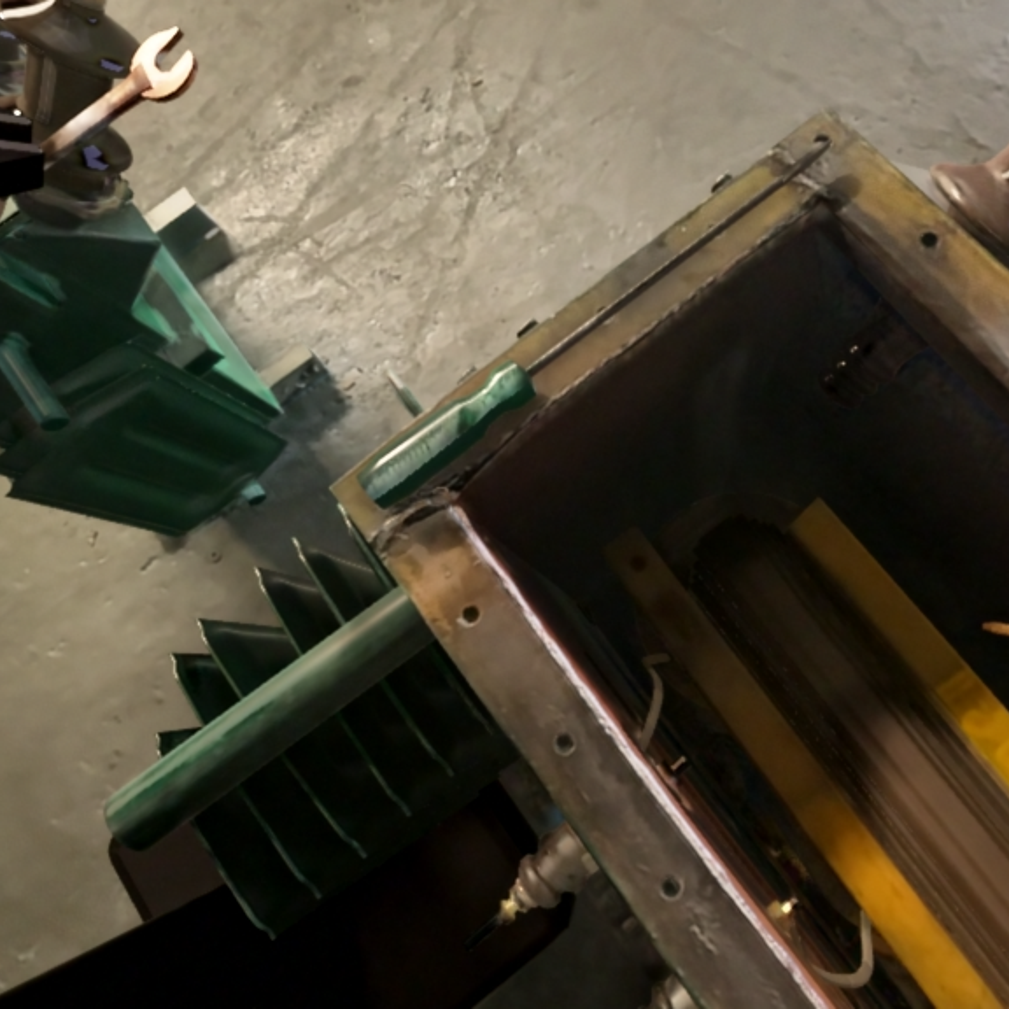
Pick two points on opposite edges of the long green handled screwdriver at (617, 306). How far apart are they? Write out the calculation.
Physical size ≈ 37.4 cm
Endpoints: (367, 494), (824, 152)
Apparent size = sqrt((824 - 367)^2 + (494 - 152)^2) = 571 px
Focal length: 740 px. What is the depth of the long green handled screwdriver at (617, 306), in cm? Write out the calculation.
Depth = focal length * physical size / apparent size = 740 * 37.4 / 571 = 48.5 cm
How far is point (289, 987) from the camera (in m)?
1.13
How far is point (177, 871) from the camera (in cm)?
118.0
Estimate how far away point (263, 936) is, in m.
0.96
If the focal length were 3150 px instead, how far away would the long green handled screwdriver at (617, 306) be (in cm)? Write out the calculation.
Depth = focal length * physical size / apparent size = 3150 * 37.4 / 571 = 206.3 cm
